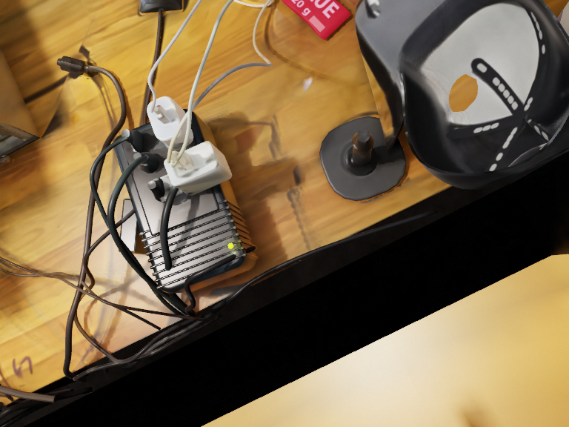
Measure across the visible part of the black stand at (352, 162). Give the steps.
Physical size ≈ 8.8 cm
Edges: (324, 174), (400, 143)
Apparent size = √((400 - 324)² + (174 - 143)²) = 82 px
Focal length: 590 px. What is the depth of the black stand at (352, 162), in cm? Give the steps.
Distance = focal length · physical size / apparent size = 590 · 8.8 / 82 = 63.3 cm
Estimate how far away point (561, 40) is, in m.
0.509
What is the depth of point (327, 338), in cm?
87.8
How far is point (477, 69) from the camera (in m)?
0.636
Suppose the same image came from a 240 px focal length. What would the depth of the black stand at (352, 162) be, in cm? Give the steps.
Distance = focal length · physical size / apparent size = 240 · 8.8 / 82 = 25.8 cm
